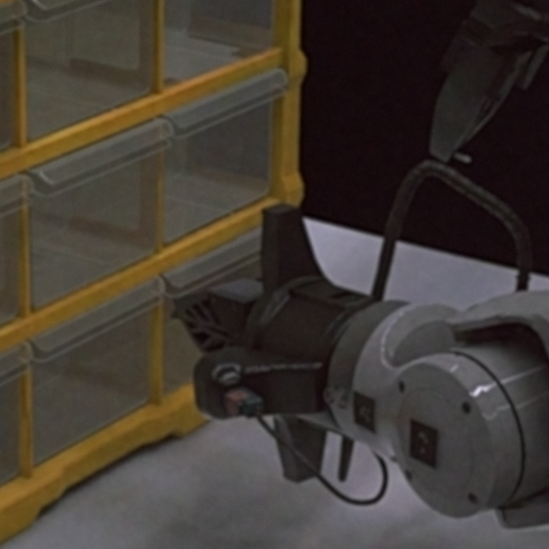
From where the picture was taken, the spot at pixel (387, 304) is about 1.21 meters away.
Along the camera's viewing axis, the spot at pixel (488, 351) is 1.12 meters out.
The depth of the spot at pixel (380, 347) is 1.17 meters.
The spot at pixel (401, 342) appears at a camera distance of 1.18 meters.
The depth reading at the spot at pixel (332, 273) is 1.69 meters.
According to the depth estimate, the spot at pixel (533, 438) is 1.11 meters from the camera.
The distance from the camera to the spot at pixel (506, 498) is 1.12 meters.
